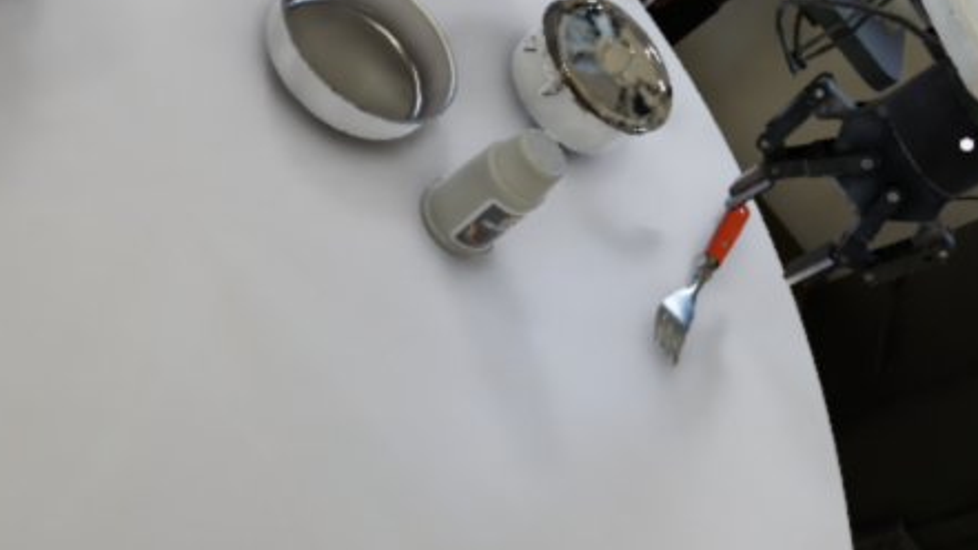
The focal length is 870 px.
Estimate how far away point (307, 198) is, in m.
0.39
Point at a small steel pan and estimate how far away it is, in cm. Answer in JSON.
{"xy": [316, 36], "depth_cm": 44.2}
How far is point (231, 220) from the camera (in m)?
0.36
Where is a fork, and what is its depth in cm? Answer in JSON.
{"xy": [670, 307], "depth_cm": 54.4}
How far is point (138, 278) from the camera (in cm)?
32.0
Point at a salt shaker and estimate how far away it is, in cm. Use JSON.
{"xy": [531, 165], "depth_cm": 40.0}
